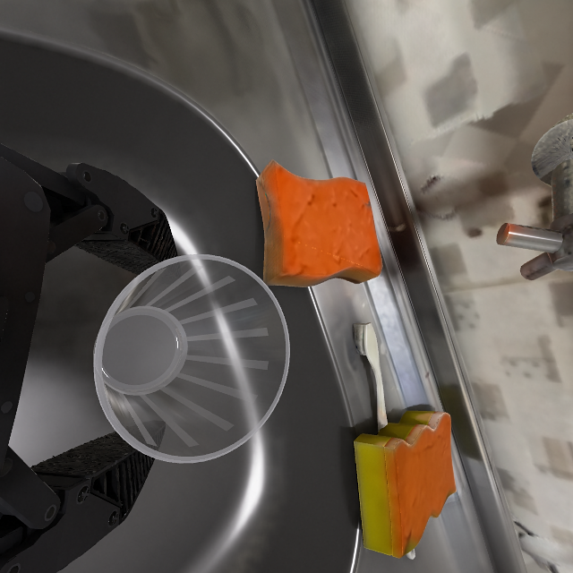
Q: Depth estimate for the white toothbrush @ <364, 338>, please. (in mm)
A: The camera is 224 millimetres from the white toothbrush @ <364, 338>.
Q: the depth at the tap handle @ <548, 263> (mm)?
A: Somewhere near 123 millimetres.
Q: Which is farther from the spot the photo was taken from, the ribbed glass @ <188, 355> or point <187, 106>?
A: It would be the ribbed glass @ <188, 355>.
